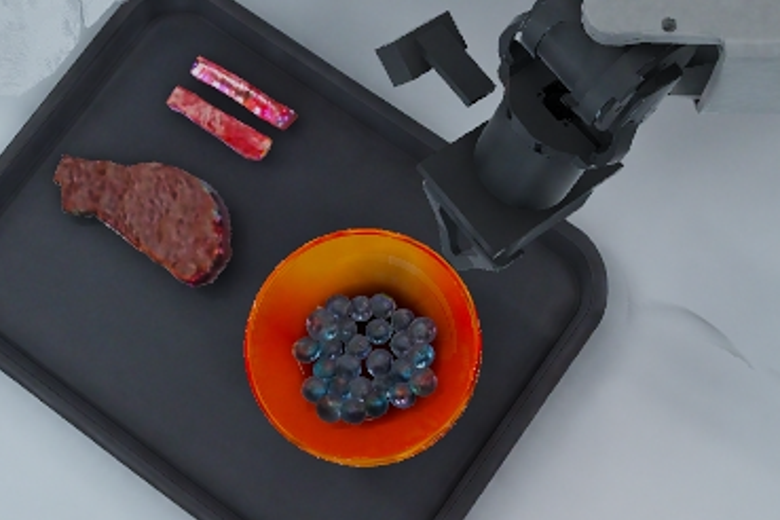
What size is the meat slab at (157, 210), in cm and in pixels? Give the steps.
Physical size ≈ 14.5 cm
Endpoints: (63, 155), (232, 254)
Size in the image = √((232 − 63)² + (254 − 155)²) = 196 px
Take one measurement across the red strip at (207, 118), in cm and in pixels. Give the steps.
Physical size ≈ 8.5 cm
Endpoints: (169, 96), (266, 152)
Size in the image = √((266 − 169)² + (152 − 96)²) = 112 px
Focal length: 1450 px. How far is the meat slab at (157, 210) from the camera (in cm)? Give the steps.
Depth = focal length × physical size / size in the image = 1450 × 14.5 / 196 = 107.3 cm
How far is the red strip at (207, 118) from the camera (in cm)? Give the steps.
Depth = focal length × physical size / size in the image = 1450 × 8.5 / 112 = 110.0 cm
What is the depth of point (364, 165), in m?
1.04
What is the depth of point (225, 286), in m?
1.03
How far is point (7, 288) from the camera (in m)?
1.04
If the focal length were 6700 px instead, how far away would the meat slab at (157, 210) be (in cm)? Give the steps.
Depth = focal length × physical size / size in the image = 6700 × 14.5 / 196 = 495.7 cm
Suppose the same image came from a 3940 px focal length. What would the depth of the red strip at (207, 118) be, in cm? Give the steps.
Depth = focal length × physical size / size in the image = 3940 × 8.5 / 112 = 299.0 cm
